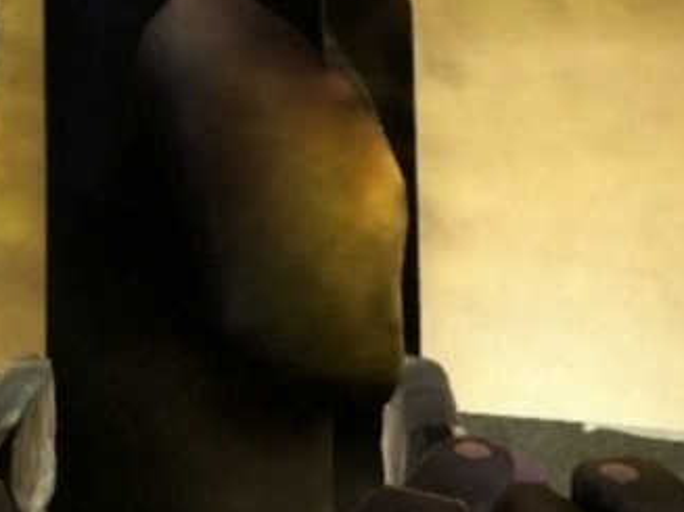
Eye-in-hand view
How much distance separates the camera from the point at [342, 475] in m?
Roughly 0.207 metres
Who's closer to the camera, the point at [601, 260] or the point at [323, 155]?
The point at [323, 155]
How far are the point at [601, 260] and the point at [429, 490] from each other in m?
Roughly 0.277 metres
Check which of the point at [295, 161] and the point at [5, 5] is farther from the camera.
The point at [5, 5]
